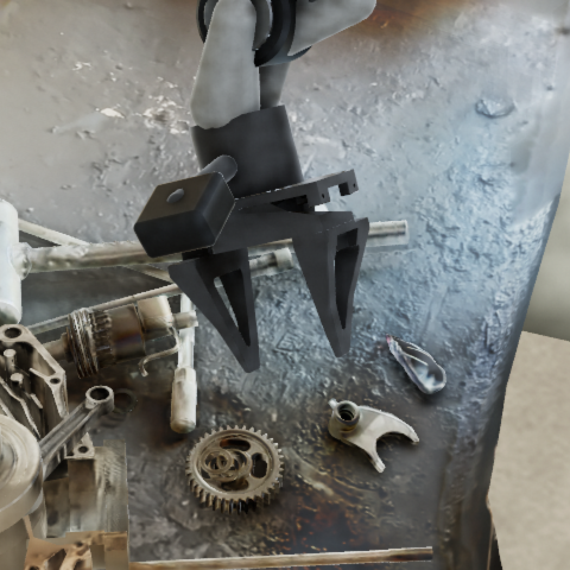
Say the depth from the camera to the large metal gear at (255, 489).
The depth is 1127 mm.
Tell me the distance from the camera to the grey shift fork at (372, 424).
1171 mm, roughly.
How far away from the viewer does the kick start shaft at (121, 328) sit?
Around 1180 mm.
